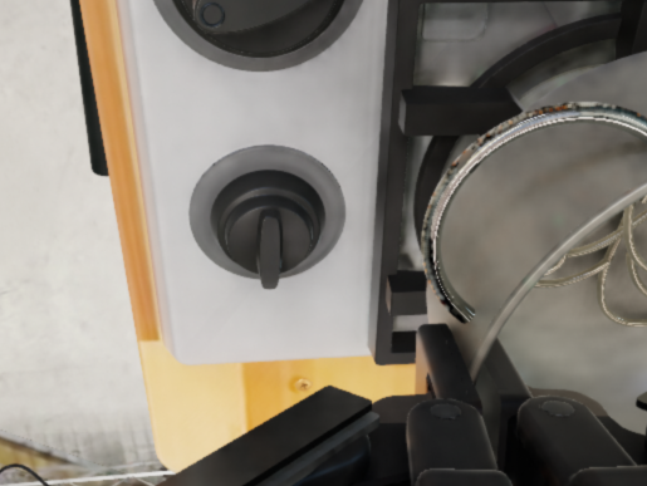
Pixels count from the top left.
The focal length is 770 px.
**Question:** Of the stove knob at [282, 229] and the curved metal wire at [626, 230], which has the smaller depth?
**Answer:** curved metal wire

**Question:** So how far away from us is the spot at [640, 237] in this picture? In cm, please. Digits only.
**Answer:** 20.6

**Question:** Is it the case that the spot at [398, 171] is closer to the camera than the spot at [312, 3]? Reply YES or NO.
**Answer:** NO

